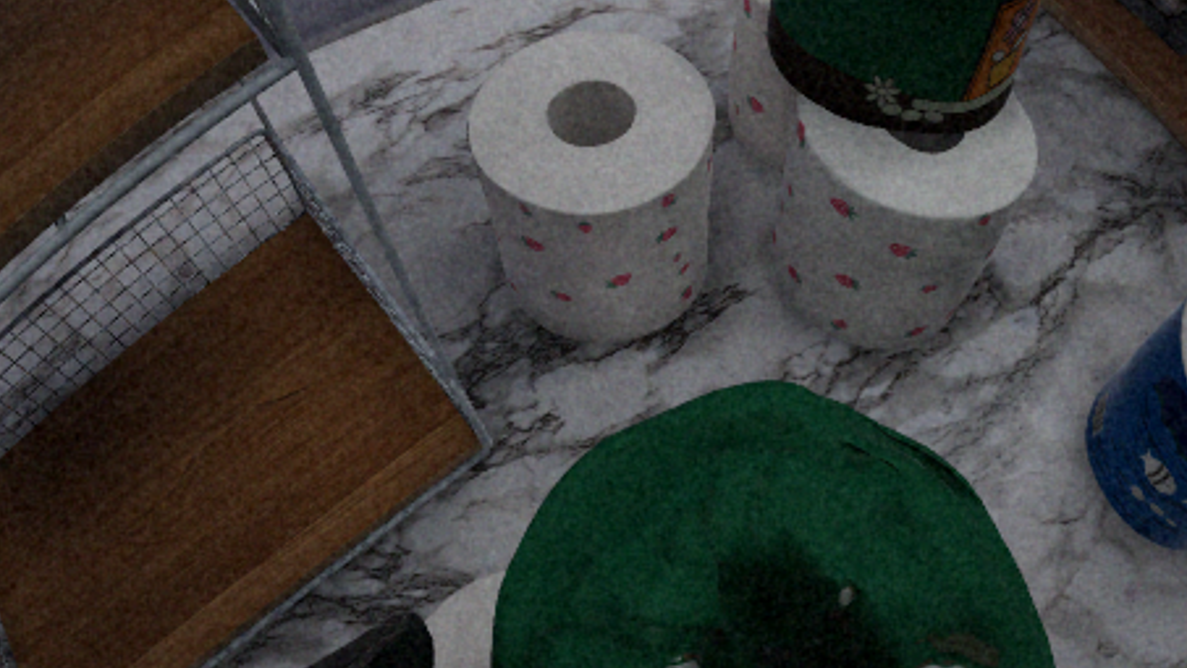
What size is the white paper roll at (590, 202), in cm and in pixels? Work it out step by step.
True size ≈ 15.5 cm
Edge pixels: (590, 29), (590, 343)
Size in pixels = 343 − 29 = 314 px
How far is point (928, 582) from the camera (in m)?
0.141
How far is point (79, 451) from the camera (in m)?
0.391
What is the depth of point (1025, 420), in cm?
38.3
